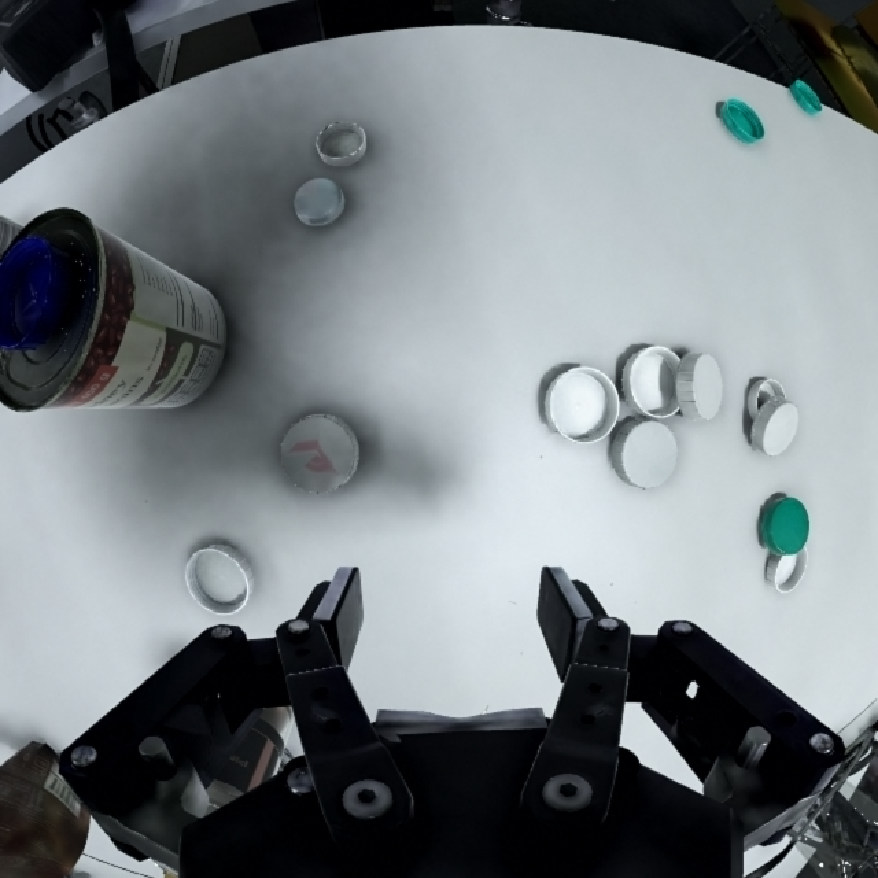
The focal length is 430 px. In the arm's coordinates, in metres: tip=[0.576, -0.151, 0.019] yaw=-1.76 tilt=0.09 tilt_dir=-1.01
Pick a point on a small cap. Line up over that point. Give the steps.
Small cap: at (310, 206)
Going straight down, the gripper lands at: (435, 527)
Gap right in the picture ≈ -0.067 m
Gap up in the picture ≈ 0.173 m
Picture right, in the arm's axes = (cos(yaw), sin(yaw)) = (cos(-1.76), sin(-1.76)) = (-0.188, -0.982)
Picture up, in the arm's axes = (-sin(yaw), cos(yaw)) = (0.982, -0.188)
Move = gap right × picture right + gap up × picture up = -0.067 × (-0.188, -0.982) + 0.173 × (0.982, -0.188) = (0.182, 0.033) m
Goal = tip + move = (0.576, -0.151) + (0.182, 0.033) = (0.758, -0.118) m
Distance to move = √(0.182² + 0.033²) = 0.185 m
Lined up already (within 0.02 m)? 0.185 ≥ 0.02, so no
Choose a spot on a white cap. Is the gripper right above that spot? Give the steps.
White cap: at (694, 376)
Going straight down, the gripper lands at: (435, 527)
Gap right in the picture ≈ 0.140 m
Gap up in the picture ≈ 0.083 m
Picture right, in the arm's axes = (cos(yaw), sin(yaw)) = (cos(-1.76), sin(-1.76)) = (-0.188, -0.982)
Picture up, in the arm's axes = (-sin(yaw), cos(yaw)) = (0.982, -0.188)
Move = gap right × picture right + gap up × picture up = 0.140 × (-0.188, -0.982) + 0.083 × (0.982, -0.188) = (0.055, -0.153) m
Goal = tip + move = (0.576, -0.151) + (0.055, -0.153) = (0.631, -0.304) m
Distance to move = √(0.055² + (-0.153)²) = 0.163 m
Lined up (within 0.02 m)? 0.163 ≥ 0.02, so no
